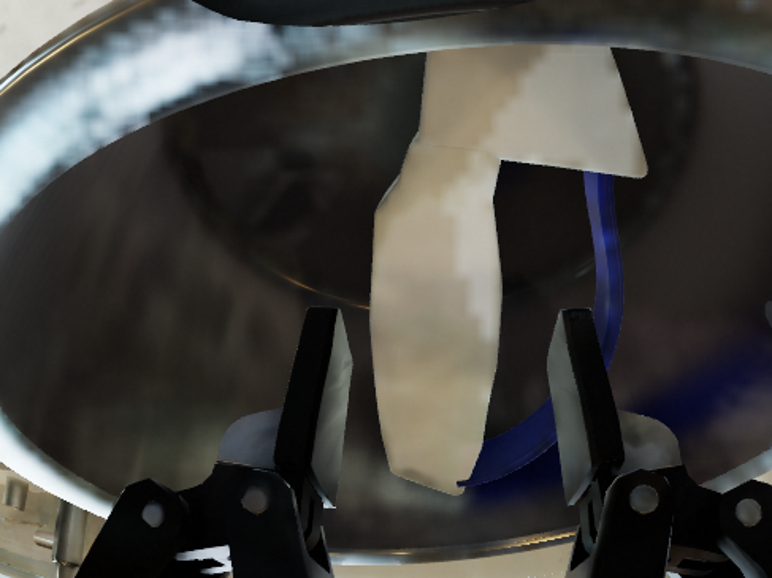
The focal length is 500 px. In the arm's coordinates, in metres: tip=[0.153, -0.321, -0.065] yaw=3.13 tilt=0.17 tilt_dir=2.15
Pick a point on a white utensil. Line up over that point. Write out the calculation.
White utensil: at (470, 133)
Spot straight below the gripper: (447, 303)
Error right in the picture ≈ 0.007 m
Error up in the picture ≈ 0.036 m
Picture right, in the arm's axes = (cos(yaw), sin(yaw)) = (cos(3.13), sin(3.13)) = (-1.000, 0.012)
Picture up, in the arm's axes = (-sin(yaw), cos(yaw)) = (-0.012, -1.000)
Move = error right × picture right + error up × picture up = 0.007 × (-1.000, 0.012) + 0.036 × (-0.012, -1.000) = (-0.007, -0.036) m
Goal = tip + move = (0.153, -0.321) + (-0.007, -0.036) = (0.146, -0.357) m
Distance to move = √((-0.007)² + (-0.036)²) = 0.037 m
Already lined up (within 0.02 m)? 0.037 ≥ 0.02, so no
